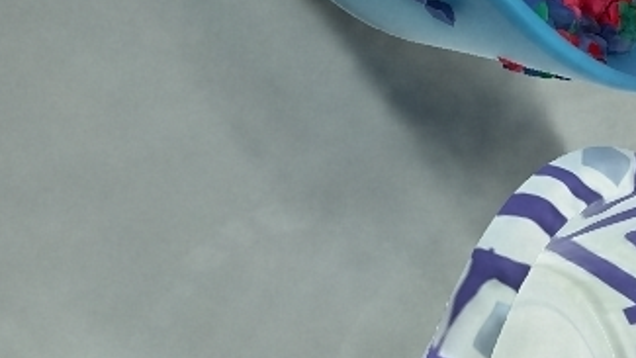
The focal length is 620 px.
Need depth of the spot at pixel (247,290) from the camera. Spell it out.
six inches
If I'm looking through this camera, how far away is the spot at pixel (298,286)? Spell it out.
six inches
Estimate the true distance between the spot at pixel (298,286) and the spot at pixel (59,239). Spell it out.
two inches
